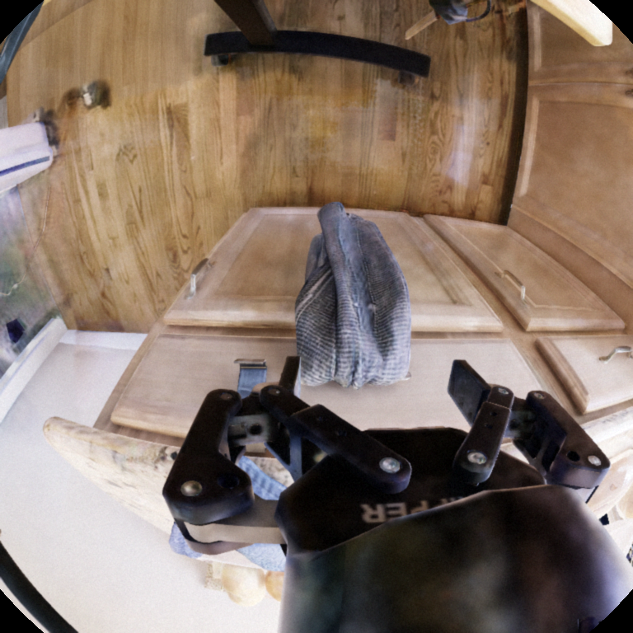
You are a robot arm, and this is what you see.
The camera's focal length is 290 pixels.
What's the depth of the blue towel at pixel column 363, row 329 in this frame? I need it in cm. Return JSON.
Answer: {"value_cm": 25.9}
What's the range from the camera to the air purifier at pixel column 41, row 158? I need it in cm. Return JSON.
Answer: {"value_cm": 65.8}
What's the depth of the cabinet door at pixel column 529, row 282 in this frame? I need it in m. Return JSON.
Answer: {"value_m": 0.475}
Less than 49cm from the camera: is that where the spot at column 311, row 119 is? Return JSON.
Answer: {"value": false}
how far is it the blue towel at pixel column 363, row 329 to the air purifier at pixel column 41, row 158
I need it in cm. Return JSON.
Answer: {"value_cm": 139.8}
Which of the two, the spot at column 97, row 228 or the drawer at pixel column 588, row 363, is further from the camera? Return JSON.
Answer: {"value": "spot at column 97, row 228"}
